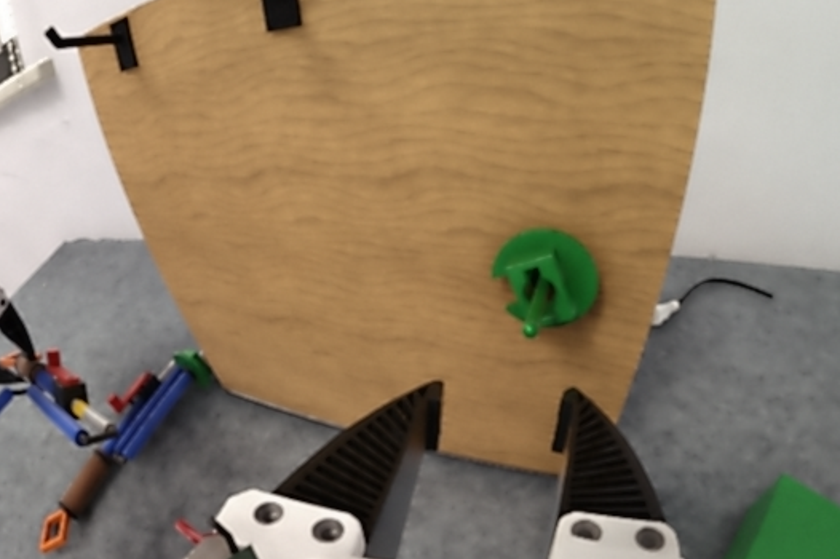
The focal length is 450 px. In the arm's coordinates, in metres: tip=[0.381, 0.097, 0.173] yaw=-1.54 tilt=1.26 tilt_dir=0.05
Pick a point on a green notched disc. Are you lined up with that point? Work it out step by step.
Green notched disc: at (577, 262)
Going straight down, the gripper lands at: (496, 554)
Gap right in the image ~ 0.022 m
Gap up in the image ~ 0.044 m
Image right, in the arm's axes = (cos(yaw), sin(yaw)) = (cos(-1.54), sin(-1.54)) = (0.031, -1.000)
Image up, in the arm's axes = (-sin(yaw), cos(yaw)) = (1.000, 0.031)
Move = gap right * image right + gap up * image up = 0.022 * (0.031, -1.000) + 0.044 * (1.000, 0.031) = (0.045, -0.021) m
Goal = tip + move = (0.381, 0.097) + (0.045, -0.021) = (0.426, 0.076) m
Distance to move = sqrt(0.045**2 + (-0.021)**2) = 0.050 m
Lined up (within 0.02 m)? 0.050 >= 0.02, so no
